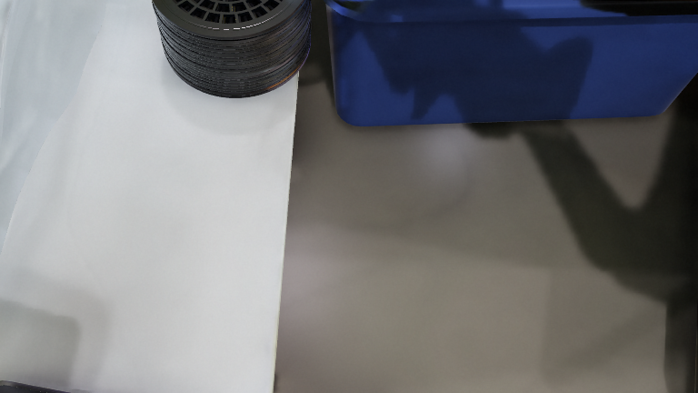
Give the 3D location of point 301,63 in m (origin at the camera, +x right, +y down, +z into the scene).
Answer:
(-0.032, -0.089, 0.531)

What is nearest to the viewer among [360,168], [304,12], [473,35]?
[304,12]

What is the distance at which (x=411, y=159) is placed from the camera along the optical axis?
97.4 centimetres

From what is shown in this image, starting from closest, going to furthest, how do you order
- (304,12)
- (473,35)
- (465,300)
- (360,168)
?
(304,12)
(473,35)
(465,300)
(360,168)

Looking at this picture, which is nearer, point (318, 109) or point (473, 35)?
point (473, 35)

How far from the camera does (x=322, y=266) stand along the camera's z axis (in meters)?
0.900

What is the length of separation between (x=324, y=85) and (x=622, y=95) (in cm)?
36.7

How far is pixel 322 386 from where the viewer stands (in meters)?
0.835

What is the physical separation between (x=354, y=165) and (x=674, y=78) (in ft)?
1.278

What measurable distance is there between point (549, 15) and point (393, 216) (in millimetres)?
293

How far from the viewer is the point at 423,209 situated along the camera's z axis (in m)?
0.942

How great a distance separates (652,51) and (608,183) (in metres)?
0.174

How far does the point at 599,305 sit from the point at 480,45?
12.61 inches

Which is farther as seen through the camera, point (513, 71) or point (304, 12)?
point (513, 71)

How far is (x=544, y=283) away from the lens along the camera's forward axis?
903 mm

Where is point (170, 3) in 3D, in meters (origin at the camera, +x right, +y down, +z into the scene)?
(-0.108, -0.116, 0.478)

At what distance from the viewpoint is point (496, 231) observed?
3.059 feet

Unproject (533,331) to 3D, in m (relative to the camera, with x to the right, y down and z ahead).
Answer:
(0.204, 0.149, 0.875)

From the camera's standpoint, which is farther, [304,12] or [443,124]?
[443,124]

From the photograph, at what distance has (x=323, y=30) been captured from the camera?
1.065m

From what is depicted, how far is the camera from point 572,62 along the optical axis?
0.883m

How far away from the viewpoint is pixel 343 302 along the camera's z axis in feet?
2.889

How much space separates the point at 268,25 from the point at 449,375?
49.9cm
